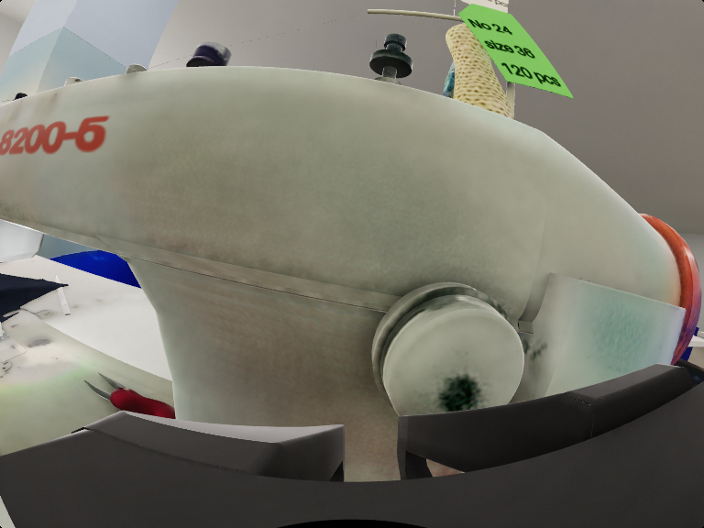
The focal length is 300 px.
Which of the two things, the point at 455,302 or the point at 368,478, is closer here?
the point at 455,302

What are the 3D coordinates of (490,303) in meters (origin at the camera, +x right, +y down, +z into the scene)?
(0.048, 0.014, 0.096)

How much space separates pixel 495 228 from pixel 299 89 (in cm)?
9.2

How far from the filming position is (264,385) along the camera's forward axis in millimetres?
112

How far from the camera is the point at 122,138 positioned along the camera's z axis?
0.095 meters

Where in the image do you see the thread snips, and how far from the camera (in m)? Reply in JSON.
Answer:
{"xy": [147, 404], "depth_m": 0.196}

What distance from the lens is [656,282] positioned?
0.356ft

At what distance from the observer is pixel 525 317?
11.1 centimetres

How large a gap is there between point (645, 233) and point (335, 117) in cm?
17.4

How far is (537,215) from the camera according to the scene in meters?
0.104

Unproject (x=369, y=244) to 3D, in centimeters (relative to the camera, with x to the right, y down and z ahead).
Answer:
(0.6, -0.7, 10.4)

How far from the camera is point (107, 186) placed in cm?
9.8

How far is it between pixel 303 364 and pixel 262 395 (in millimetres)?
24

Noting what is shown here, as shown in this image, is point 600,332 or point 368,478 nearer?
point 600,332

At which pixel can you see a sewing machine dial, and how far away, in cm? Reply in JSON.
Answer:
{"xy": [440, 339], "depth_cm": 8.2}

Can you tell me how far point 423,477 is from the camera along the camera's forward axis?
0.207 feet

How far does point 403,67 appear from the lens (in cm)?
11.4

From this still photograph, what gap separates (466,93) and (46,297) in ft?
2.335
